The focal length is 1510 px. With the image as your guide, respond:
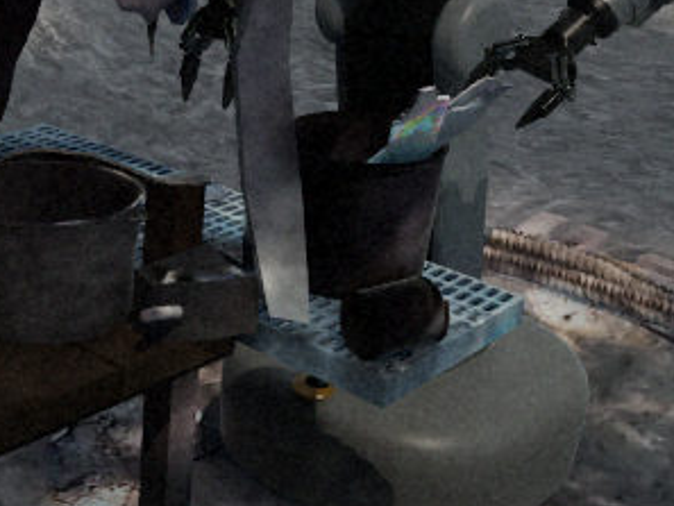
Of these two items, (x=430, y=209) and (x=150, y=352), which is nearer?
(x=150, y=352)

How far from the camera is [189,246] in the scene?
5.626 ft

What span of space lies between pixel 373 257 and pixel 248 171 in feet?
0.81

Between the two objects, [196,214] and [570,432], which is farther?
[570,432]

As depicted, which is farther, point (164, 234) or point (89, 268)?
point (164, 234)

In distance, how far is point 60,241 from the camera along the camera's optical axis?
5.112 feet

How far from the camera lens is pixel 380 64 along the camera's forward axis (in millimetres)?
2230

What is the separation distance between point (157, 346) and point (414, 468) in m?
0.78

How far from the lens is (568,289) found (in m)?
3.27

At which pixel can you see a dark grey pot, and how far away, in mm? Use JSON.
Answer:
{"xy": [55, 266], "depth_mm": 1569}

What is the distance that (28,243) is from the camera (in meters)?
1.55

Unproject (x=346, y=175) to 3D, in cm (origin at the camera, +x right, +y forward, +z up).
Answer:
(1.0, 170.5, 8.7)

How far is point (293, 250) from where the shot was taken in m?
1.62

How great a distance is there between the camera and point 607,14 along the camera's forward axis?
184.1 cm

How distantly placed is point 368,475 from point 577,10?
831 mm

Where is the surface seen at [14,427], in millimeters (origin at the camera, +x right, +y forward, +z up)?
(-319, 1479, -174)

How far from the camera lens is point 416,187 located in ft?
5.68

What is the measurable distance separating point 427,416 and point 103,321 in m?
0.83
